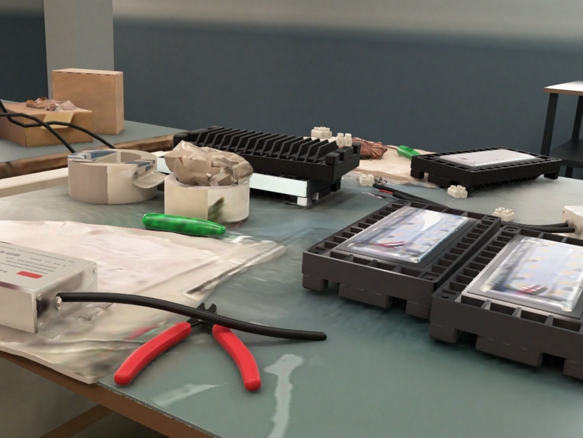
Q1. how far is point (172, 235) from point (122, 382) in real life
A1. About 31.5 cm.

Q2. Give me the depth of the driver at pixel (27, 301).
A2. About 49.1 cm.

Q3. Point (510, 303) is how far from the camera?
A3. About 51.3 cm.

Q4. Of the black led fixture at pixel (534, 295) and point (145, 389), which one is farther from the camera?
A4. The black led fixture at pixel (534, 295).

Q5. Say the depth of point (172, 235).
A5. About 73.7 cm.

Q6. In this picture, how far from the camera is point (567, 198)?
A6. About 104.0 cm.

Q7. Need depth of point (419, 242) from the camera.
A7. About 63.3 cm.

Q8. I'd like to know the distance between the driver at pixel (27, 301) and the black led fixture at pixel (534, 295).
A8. About 39.2 cm.

